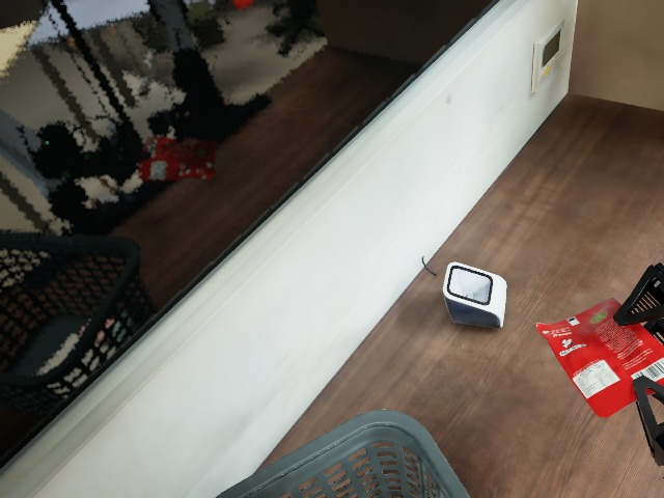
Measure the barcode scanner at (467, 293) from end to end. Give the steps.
True size: about 11.9 cm
Edge pixels: (443, 290), (505, 299)
Apparent size = sqrt((505 - 443)^2 + (299 - 290)^2) = 63 px
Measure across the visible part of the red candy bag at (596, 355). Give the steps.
True size: about 10.6 cm
Edge pixels: (567, 375), (643, 326)
Apparent size = sqrt((643 - 567)^2 + (375 - 326)^2) = 90 px
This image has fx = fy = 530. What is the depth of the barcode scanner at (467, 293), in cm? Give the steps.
Distance from the camera = focal length * true size / apparent size = 530 * 11.9 / 63 = 100.1 cm
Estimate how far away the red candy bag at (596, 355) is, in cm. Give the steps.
Distance from the camera = focal length * true size / apparent size = 530 * 10.6 / 90 = 62.4 cm
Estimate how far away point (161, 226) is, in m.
0.631
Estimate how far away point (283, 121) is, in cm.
72.2
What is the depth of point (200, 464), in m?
0.793
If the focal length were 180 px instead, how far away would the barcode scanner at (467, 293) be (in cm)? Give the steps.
Distance from the camera = focal length * true size / apparent size = 180 * 11.9 / 63 = 34.0 cm
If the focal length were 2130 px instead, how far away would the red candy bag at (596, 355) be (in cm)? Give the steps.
Distance from the camera = focal length * true size / apparent size = 2130 * 10.6 / 90 = 250.9 cm
